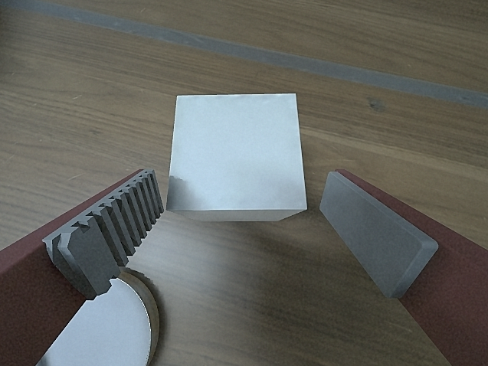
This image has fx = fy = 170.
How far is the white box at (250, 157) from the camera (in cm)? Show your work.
Actual size ≈ 6.6 cm
Edge pixels: (170, 159), (301, 156)
Size in pixels = √((301 − 170)² + (159 − 156)²) = 131 px
Distance from the camera = focal length × actual size ÷ size in pixels = 170 × 6.6 ÷ 131 = 8.6 cm
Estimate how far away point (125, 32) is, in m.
0.20
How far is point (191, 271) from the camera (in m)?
0.14
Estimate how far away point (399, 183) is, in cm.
14.9
